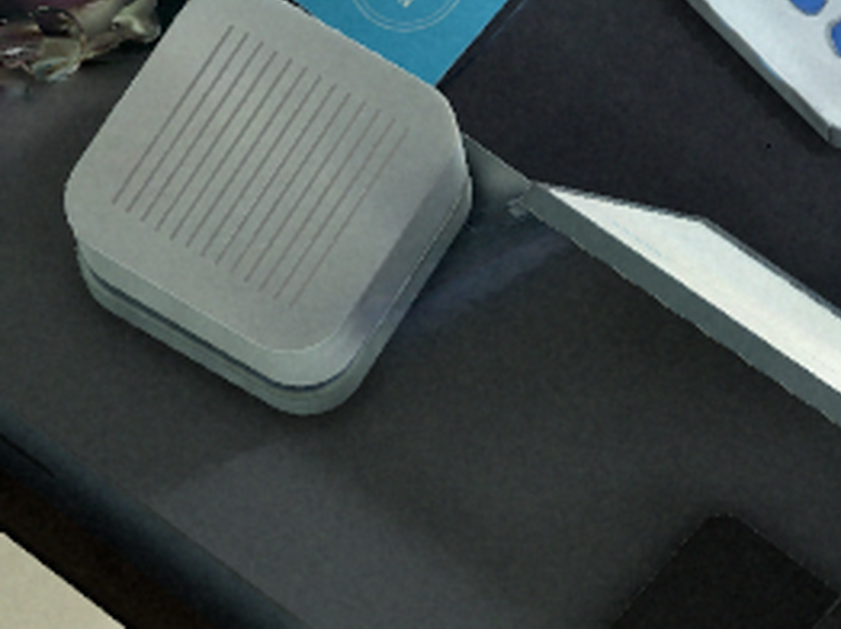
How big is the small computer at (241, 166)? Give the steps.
True size ≈ 13.3 cm
Endpoints: (125, 91), (407, 273)
Apparent size = sqrt((407 - 125)^2 + (273 - 91)^2) = 336 px
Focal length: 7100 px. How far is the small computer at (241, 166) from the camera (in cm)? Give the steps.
Depth = focal length * true size / apparent size = 7100 * 13.3 / 336 = 281.0 cm
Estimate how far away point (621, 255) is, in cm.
273.6
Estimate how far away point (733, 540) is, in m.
2.820
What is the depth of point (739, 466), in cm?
284.2
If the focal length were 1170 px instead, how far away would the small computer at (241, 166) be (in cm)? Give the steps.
Depth = focal length * true size / apparent size = 1170 * 13.3 / 336 = 46.3 cm
